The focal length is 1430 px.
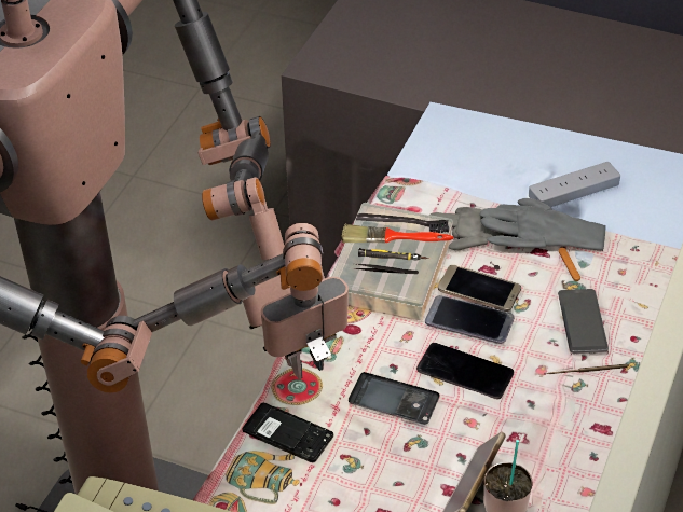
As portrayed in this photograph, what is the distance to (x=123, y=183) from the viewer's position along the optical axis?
4193 millimetres

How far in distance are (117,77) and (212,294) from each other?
0.472 m

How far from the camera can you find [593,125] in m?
3.077

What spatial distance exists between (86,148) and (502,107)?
43.22 inches

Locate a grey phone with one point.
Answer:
(575, 308)

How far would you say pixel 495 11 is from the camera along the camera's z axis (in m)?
3.389

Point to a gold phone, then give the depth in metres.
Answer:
[508, 293], 2.703 metres

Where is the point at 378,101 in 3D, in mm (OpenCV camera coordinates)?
(81, -341, 3158)

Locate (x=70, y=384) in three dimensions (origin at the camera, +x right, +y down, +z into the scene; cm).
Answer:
(-52.0, 24.6, 274.9)

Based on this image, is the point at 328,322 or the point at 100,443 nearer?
the point at 328,322

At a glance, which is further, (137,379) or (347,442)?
(137,379)

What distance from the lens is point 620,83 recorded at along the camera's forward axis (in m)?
3.181

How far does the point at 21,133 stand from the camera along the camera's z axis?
220.8 cm

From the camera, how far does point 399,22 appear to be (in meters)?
3.363

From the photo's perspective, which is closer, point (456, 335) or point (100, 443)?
point (456, 335)

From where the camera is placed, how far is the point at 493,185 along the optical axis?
115.78 inches

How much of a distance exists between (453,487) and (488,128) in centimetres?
95.9

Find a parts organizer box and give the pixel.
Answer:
(406, 289)

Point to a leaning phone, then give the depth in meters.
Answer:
[467,489], 2.315 meters

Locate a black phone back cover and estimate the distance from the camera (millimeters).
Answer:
(366, 385), 2556 millimeters

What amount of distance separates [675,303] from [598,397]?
0.341 meters

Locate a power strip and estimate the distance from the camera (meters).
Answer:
[559,195], 2.874 meters

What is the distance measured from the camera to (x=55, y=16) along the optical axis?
2.308 meters
